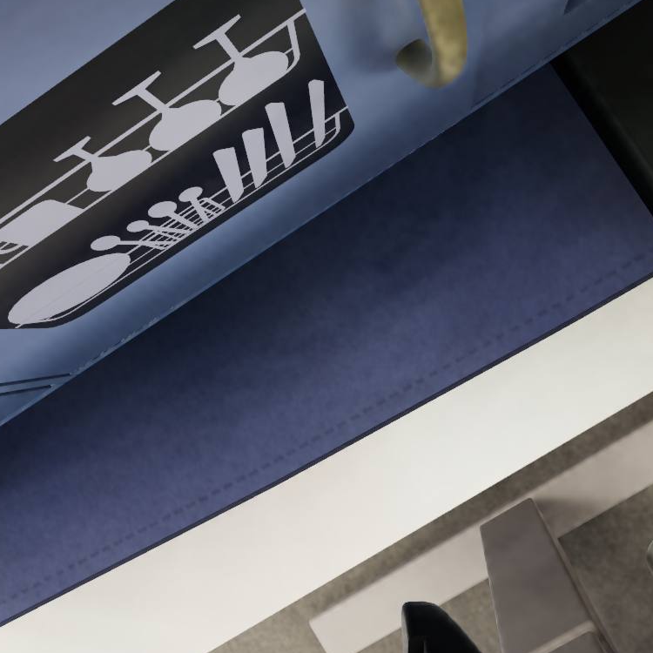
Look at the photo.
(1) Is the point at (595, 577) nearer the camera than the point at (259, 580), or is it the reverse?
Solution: The point at (259, 580)
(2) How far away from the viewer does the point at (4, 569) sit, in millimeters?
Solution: 493 mm
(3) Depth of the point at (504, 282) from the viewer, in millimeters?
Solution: 445 mm
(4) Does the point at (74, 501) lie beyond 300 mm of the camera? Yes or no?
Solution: Yes
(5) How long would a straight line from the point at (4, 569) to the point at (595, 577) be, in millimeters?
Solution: 915 mm
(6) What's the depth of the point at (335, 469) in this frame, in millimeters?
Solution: 461 mm
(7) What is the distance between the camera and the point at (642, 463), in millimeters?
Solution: 1099 mm
